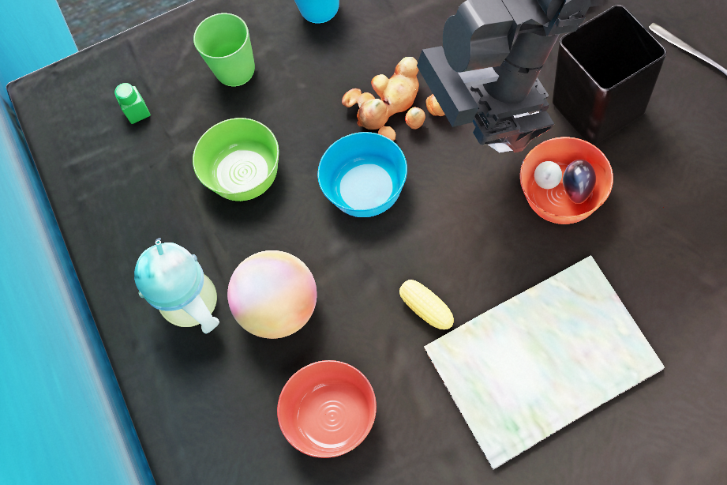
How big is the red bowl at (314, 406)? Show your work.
Physical size ≈ 11.7 cm
Edges: (291, 444), (362, 373)
Size in the image = sqrt((362 - 291)^2 + (444 - 373)^2) = 100 px
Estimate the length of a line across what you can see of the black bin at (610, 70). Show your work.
Physical size ≈ 15.7 cm
Edges: (560, 112), (651, 33)
Size in the image = sqrt((651 - 560)^2 + (112 - 33)^2) = 121 px
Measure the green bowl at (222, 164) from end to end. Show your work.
Physical size ≈ 11.4 cm
Edges: (192, 159), (278, 159)
Size in the image = 278 - 192 = 86 px
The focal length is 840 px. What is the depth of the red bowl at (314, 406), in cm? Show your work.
Depth = focal length * physical size / size in the image = 840 * 11.7 / 100 = 98.3 cm
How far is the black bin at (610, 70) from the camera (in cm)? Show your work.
Depth = focal length * physical size / size in the image = 840 * 15.7 / 121 = 109.0 cm
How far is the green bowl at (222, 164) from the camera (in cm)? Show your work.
Depth = focal length * physical size / size in the image = 840 * 11.4 / 86 = 111.3 cm
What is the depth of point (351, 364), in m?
1.056
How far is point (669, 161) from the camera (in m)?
1.127
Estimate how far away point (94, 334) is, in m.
1.137
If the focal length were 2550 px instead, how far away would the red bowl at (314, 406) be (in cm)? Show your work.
Depth = focal length * physical size / size in the image = 2550 * 11.7 / 100 = 298.4 cm
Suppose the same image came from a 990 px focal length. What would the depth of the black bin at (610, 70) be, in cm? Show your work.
Depth = focal length * physical size / size in the image = 990 * 15.7 / 121 = 128.5 cm
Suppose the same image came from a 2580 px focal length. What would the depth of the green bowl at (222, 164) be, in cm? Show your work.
Depth = focal length * physical size / size in the image = 2580 * 11.4 / 86 = 342.0 cm
